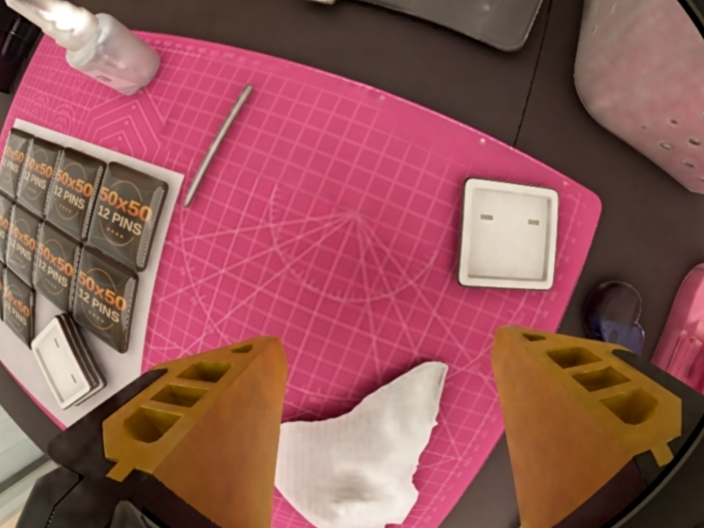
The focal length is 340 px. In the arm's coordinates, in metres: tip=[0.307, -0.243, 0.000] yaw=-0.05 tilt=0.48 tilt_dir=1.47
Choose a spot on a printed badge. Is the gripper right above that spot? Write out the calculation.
Printed badge: pixel (41, 176)
Spot straight below the gripper: (384, 310)
Gap right in the picture: about -0.228 m
Gap up in the picture: about 0.085 m
Picture right, in the arm's axes = (cos(yaw), sin(yaw)) = (cos(-0.05), sin(-0.05)) = (0.999, -0.050)
Picture up, in the arm's axes = (-sin(yaw), cos(yaw)) = (0.050, 0.999)
Move = gap right * picture right + gap up * picture up = -0.228 * (0.999, -0.050) + 0.085 * (0.050, 0.999) = (-0.224, 0.096) m
Target = tip + move = (0.307, -0.243) + (-0.224, 0.096) = (0.083, -0.147) m
Distance to move = sqrt((-0.224)^2 + 0.096^2) = 0.244 m
Lined up (within 0.02 m)? 0.244 >= 0.02, so no
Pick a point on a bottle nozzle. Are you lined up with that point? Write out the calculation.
Bottle nozzle: pixel (80, 24)
Spot straight below the gripper: (384, 310)
Gap right in the picture: about -0.134 m
Gap up in the picture: about 0.136 m
Picture right, in the arm's axes = (cos(yaw), sin(yaw)) = (cos(-0.05), sin(-0.05)) = (0.999, -0.050)
Picture up, in the arm's axes = (-sin(yaw), cos(yaw)) = (0.050, 0.999)
Move = gap right * picture right + gap up * picture up = -0.134 * (0.999, -0.050) + 0.136 * (0.050, 0.999) = (-0.127, 0.143) m
Target = tip + move = (0.307, -0.243) + (-0.127, 0.143) = (0.180, -0.100) m
Distance to move = sqrt((-0.127)^2 + 0.143^2) = 0.191 m
Lined up (within 0.02 m)? 0.191 >= 0.02, so no
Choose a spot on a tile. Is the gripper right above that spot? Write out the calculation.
Tile: pixel (22, 318)
Spot straight below the gripper: (384, 310)
Gap right in the picture: about -0.266 m
Gap up in the picture: about -0.013 m
Picture right, in the arm's axes = (cos(yaw), sin(yaw)) = (cos(-0.05), sin(-0.05)) = (0.999, -0.050)
Picture up, in the arm's axes = (-sin(yaw), cos(yaw)) = (0.050, 0.999)
Move = gap right * picture right + gap up * picture up = -0.266 * (0.999, -0.050) + (-0.013) * (0.050, 0.999) = (-0.266, 0.000) m
Target = tip + move = (0.307, -0.243) + (-0.266, 0.000) = (0.041, -0.243) m
Distance to move = sqrt((-0.266)^2 + 0.000^2) = 0.266 m
Lined up (within 0.02 m)? 0.266 >= 0.02, so no
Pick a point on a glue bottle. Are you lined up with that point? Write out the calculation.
Glue bottle: pixel (132, 59)
Spot straight below the gripper: (384, 310)
Gap right in the picture: about -0.129 m
Gap up in the picture: about 0.135 m
Picture right, in the arm's axes = (cos(yaw), sin(yaw)) = (cos(-0.05), sin(-0.05)) = (0.999, -0.050)
Picture up, in the arm's axes = (-sin(yaw), cos(yaw)) = (0.050, 0.999)
Move = gap right * picture right + gap up * picture up = -0.129 * (0.999, -0.050) + 0.135 * (0.050, 0.999) = (-0.122, 0.141) m
Target = tip + move = (0.307, -0.243) + (-0.122, 0.141) = (0.185, -0.102) m
Distance to move = sqrt((-0.122)^2 + 0.141^2) = 0.186 m
Lined up (within 0.02 m)? 0.186 >= 0.02, so no
